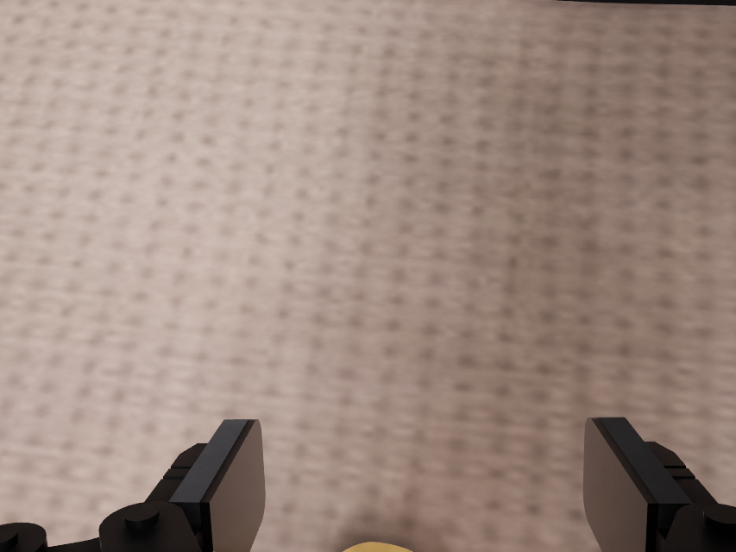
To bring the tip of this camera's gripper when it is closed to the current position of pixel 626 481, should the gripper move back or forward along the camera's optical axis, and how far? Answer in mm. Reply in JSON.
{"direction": "back", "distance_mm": 30}

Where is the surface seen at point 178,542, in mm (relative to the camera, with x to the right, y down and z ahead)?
(-26, 37, 98)

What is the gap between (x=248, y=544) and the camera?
136 millimetres

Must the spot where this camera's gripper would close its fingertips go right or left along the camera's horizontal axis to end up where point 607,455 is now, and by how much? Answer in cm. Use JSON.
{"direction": "right", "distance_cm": 3.2}

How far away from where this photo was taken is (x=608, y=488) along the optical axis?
0.128 meters

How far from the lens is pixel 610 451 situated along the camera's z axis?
0.126m

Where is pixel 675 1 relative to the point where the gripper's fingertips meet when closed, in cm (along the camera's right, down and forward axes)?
(14.2, -17.6, 21.2)

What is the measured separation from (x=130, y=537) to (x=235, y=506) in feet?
0.094

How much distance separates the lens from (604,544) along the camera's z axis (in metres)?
0.132

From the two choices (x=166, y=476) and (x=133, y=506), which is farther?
(x=166, y=476)

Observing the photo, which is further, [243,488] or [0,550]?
[243,488]

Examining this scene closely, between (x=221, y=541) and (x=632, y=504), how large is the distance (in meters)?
0.067

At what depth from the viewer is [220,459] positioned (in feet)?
0.415

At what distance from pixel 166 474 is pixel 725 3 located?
35.6 cm

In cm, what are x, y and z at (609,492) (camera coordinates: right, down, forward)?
(4.3, 3.9, 12.8)

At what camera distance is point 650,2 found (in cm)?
36.2

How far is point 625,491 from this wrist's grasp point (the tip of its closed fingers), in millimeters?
43

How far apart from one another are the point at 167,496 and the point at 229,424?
2.2 centimetres

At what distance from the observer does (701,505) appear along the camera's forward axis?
0.104 m

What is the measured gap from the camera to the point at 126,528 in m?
0.103

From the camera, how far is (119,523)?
104 millimetres

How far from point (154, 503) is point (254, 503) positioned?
0.035 m

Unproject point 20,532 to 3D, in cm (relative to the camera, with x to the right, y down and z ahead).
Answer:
(-5.0, 3.7, 10.2)

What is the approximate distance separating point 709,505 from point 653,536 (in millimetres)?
11

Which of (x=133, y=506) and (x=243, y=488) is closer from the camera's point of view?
(x=133, y=506)
